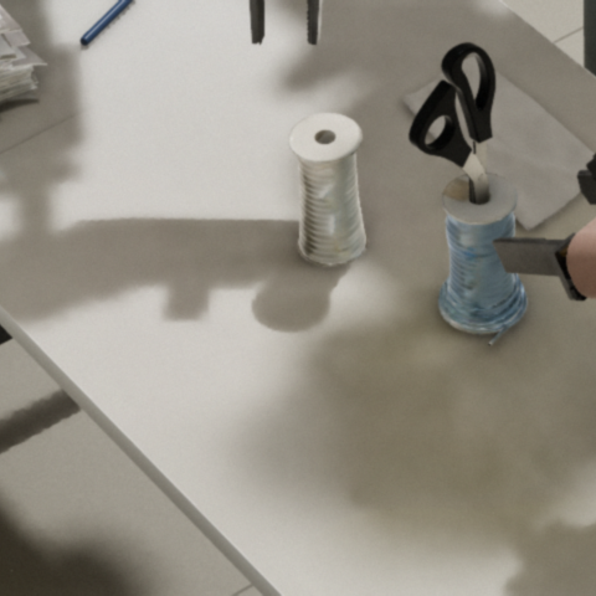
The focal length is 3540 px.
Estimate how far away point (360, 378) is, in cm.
252.5
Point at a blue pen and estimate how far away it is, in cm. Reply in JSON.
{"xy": [106, 19], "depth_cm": 281.4}
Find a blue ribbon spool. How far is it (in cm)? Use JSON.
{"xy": [469, 297], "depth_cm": 254.0}
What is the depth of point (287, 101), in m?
2.75
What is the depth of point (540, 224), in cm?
263.5
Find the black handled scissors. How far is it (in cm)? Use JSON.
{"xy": [478, 129], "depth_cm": 245.0}
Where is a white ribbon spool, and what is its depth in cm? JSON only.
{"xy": [320, 240], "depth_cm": 259.6}
